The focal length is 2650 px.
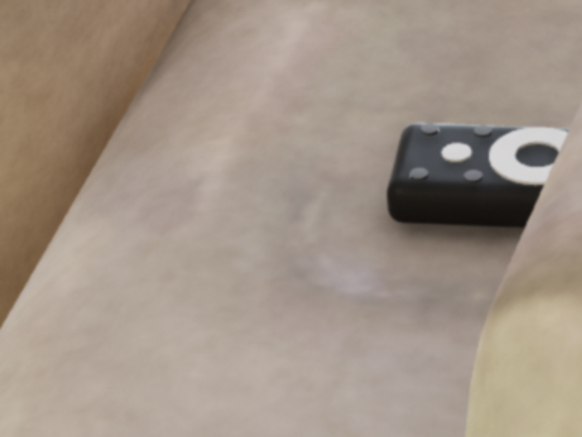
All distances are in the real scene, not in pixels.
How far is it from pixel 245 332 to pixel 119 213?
8.5 cm

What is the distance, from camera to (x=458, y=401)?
729 millimetres

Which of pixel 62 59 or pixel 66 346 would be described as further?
pixel 62 59

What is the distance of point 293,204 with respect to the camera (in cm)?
81.0

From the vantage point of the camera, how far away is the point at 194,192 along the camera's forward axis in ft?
2.693

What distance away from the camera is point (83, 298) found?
791mm

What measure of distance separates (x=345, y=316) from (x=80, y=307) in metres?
0.082

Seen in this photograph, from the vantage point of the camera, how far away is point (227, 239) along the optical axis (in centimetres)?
79.8

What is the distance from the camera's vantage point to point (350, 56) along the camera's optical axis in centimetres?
87.5

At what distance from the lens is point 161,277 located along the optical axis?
0.786 meters

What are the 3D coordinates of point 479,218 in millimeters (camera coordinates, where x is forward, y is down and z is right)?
(786, 0, 56)

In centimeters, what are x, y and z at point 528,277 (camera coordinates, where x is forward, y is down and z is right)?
(52.4, 1.2, 4.7)

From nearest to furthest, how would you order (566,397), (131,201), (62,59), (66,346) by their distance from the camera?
(566,397), (66,346), (131,201), (62,59)

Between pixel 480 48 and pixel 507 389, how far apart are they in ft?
1.216

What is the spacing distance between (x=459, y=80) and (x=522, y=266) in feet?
1.086

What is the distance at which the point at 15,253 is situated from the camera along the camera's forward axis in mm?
935

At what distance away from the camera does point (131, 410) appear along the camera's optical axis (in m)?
0.736

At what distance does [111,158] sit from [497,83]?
0.130 m

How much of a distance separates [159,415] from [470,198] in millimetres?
118

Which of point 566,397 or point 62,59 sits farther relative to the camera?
point 62,59

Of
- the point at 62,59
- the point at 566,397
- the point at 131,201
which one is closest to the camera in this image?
the point at 566,397

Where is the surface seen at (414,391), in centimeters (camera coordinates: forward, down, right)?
(73.4, 4.8, 3.4)
